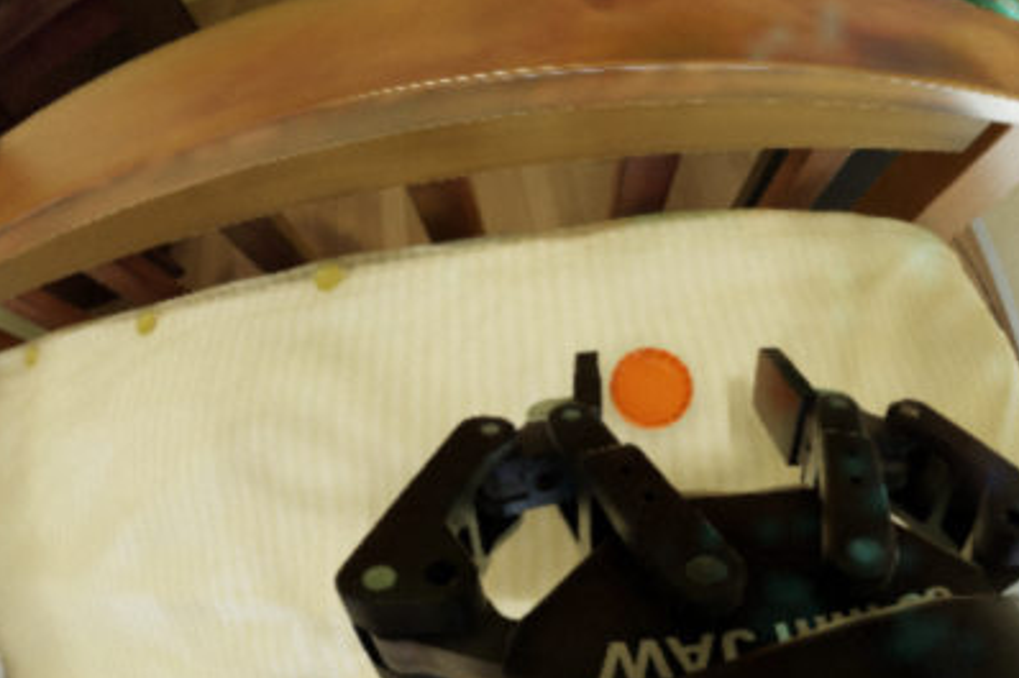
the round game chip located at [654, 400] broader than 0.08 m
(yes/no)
No.

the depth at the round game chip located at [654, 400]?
0.196 m.

